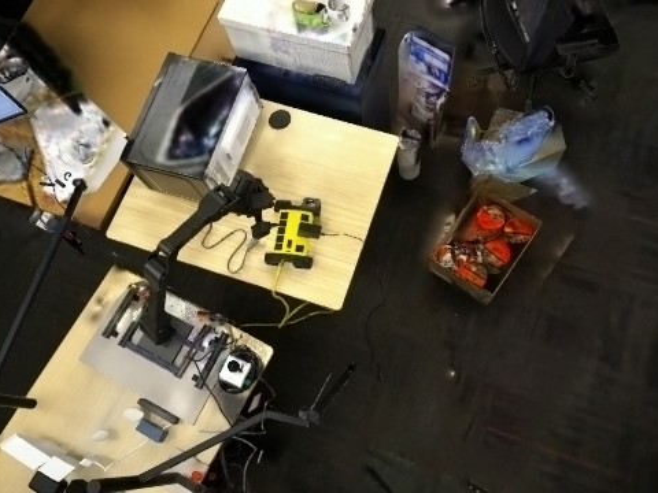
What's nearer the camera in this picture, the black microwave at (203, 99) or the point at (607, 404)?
That would be the black microwave at (203, 99).
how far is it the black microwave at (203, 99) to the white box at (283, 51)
approx 46cm
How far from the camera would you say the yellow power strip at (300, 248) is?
Roughly 195cm.
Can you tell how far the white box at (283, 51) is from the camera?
223cm from the camera.
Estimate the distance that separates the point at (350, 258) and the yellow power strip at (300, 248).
Close to 17cm.
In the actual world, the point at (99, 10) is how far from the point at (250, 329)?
~161cm
